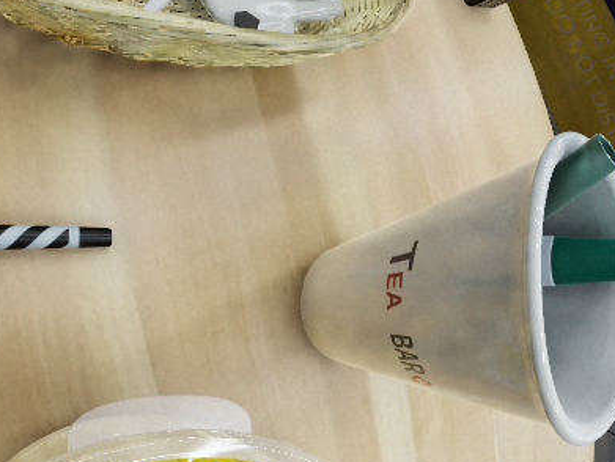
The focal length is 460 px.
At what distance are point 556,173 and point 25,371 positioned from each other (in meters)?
0.194

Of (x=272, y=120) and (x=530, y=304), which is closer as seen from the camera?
(x=530, y=304)

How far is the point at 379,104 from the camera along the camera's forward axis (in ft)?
0.874

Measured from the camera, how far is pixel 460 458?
0.263 m

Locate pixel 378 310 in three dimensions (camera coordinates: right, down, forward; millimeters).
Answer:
(25, 27, 157)

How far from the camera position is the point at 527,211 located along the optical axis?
0.102 metres

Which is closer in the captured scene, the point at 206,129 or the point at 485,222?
the point at 485,222

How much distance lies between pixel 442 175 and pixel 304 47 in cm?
15.5

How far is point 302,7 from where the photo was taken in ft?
0.691

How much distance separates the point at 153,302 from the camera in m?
0.179

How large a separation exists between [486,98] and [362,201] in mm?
167

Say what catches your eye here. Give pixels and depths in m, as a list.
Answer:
- white cup [538, 362]: 0.095 m

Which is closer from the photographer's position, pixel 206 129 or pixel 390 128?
pixel 206 129

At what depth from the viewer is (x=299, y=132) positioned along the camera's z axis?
0.232 m

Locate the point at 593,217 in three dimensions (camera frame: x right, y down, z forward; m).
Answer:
(0.107, -0.006, 0.150)

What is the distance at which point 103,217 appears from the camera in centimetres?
17.3

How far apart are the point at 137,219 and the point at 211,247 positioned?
0.113 feet

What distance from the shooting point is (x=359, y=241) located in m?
0.193
